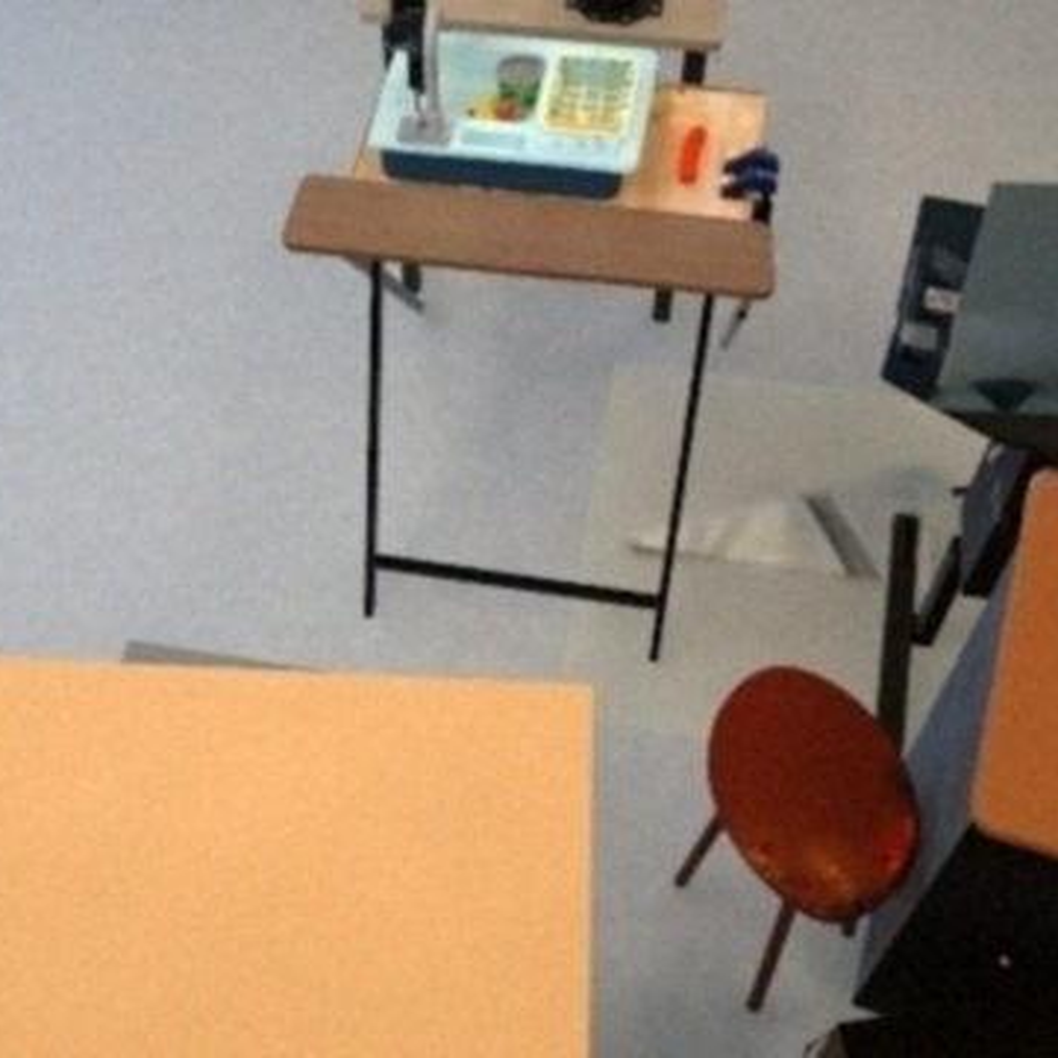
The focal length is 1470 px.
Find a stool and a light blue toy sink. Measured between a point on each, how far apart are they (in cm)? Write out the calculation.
Stool: pixel (827, 753), depth ≈ 195.6 cm
Light blue toy sink: pixel (559, 160), depth ≈ 207.4 cm
Difference across the image ≈ 88.9 cm
Depth difference = 207.4 - 195.6 = 11.8 cm
Total distance = sqrt(difference across the image^2 + depth difference^2) = sqrt(88.9^2 + 11.8^2) = 89.7 cm
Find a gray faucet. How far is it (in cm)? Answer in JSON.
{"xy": [433, 110], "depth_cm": 206.2}
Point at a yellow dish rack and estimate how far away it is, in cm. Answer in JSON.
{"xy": [545, 124], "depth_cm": 210.7}
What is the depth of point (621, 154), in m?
2.072
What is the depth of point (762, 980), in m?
2.131
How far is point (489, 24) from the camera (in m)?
2.413
